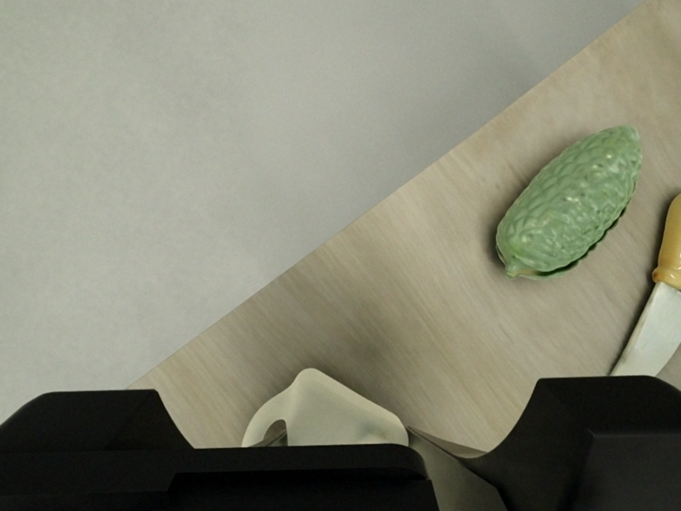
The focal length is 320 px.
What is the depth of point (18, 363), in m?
0.87
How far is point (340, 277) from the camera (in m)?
0.18
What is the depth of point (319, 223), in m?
0.93
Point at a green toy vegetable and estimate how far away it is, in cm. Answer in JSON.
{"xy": [598, 167], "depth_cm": 14.6}
